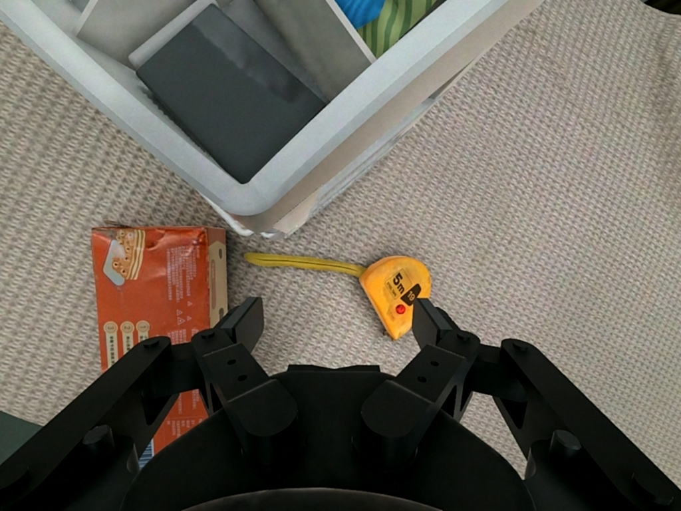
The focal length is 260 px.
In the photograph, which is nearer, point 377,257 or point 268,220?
point 268,220

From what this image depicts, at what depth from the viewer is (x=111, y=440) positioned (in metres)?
0.063

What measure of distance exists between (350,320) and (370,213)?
0.121m

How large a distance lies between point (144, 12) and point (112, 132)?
0.807 ft

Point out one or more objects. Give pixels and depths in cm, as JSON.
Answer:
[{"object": "yellow tape measure", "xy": [379, 281], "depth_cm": 26.0}]

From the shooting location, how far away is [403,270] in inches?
10.38

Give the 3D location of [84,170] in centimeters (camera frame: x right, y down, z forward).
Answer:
(-24.2, -8.1, 24.6)

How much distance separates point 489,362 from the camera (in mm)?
95

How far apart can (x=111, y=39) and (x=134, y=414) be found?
10.7 cm

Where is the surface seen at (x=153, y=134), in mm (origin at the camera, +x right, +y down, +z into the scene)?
(-46, -30, 65)

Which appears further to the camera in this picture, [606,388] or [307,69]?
[606,388]

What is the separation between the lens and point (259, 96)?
76mm

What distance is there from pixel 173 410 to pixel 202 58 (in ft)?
0.837

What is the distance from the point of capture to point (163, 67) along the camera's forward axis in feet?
0.236

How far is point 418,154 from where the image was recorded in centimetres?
29.3

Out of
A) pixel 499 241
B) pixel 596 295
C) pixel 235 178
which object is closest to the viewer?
pixel 235 178

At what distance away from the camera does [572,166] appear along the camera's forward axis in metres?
0.327

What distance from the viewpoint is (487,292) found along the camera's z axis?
1.034 ft
